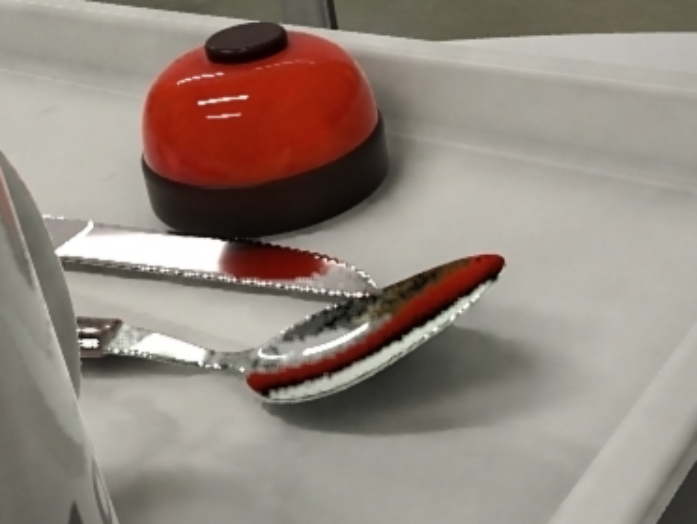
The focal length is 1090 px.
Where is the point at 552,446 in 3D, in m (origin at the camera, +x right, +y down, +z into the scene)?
(0.038, 0.034, 0.205)

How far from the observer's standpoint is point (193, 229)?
0.295 metres

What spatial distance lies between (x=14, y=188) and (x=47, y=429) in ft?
0.244

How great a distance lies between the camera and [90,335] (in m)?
0.245

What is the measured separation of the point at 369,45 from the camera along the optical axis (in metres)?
0.334

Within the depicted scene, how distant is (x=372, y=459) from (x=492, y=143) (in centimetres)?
13.0

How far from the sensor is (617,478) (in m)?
0.162

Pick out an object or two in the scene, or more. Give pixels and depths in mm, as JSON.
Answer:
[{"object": "red dome", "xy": [281, 96], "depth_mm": 281}]

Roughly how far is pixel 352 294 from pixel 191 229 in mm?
61

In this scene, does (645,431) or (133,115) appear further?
(133,115)

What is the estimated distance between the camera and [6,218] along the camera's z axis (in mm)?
115

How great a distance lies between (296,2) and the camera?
73.81 inches

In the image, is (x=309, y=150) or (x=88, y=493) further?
(x=309, y=150)

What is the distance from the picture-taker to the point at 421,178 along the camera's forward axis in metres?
0.307

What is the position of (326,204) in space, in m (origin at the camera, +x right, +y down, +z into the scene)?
(-0.006, -0.015, 0.290)

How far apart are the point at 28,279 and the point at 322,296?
0.144m

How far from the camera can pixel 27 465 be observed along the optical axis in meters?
0.114

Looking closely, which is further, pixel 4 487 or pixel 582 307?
pixel 582 307
